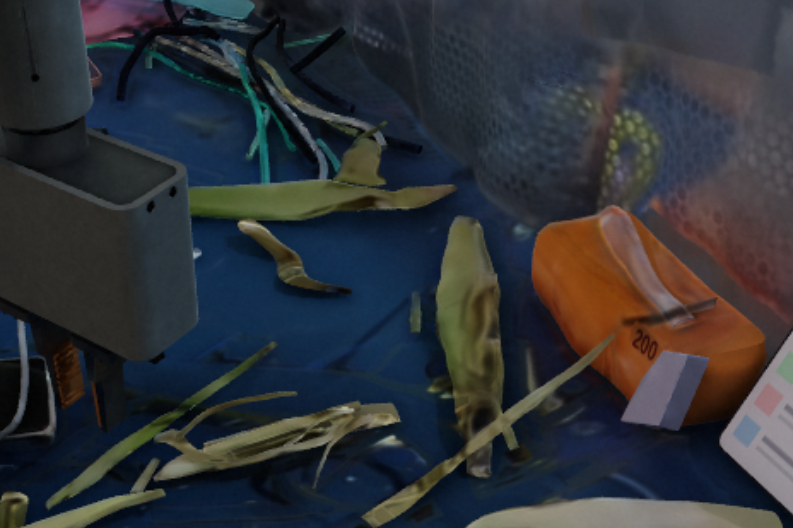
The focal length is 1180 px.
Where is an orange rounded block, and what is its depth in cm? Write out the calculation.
Location: (645, 294)
Opposite edges: (594, 368), (686, 267)
Apparent span = sqrt((686 - 594)^2 + (368 - 267)^2) = 137 px
Real span ≈ 8.4 cm
Depth = focal length * real span / apparent span = 1180 * 8.4 / 137 = 72.4 cm
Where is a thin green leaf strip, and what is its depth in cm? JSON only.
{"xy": [99, 467], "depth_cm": 66.7}
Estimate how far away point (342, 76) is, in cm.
112.4
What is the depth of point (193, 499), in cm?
65.6
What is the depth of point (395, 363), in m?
0.762
